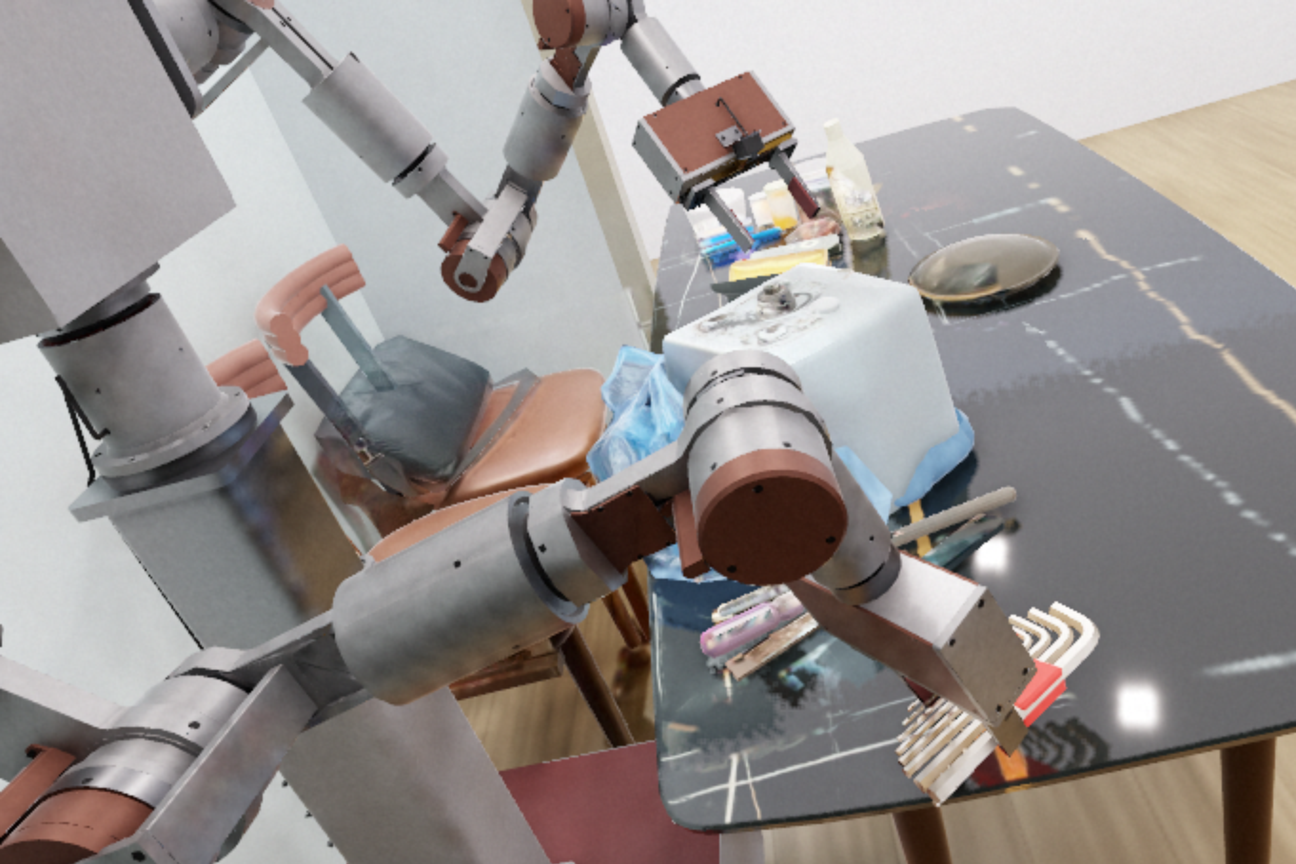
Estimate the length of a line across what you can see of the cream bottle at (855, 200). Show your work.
True size: about 16.6 cm
Opposite edges: (836, 140), (868, 237)
Apparent size = sqrt((868 - 836)^2 + (237 - 140)^2) = 102 px
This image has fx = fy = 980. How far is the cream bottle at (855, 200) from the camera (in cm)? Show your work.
Depth = focal length * true size / apparent size = 980 * 16.6 / 102 = 159.5 cm
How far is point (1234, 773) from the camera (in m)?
1.04
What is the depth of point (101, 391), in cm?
80.0
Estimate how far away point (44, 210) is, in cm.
68.1
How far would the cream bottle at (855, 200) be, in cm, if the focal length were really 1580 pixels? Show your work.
Depth = focal length * true size / apparent size = 1580 * 16.6 / 102 = 257.1 cm
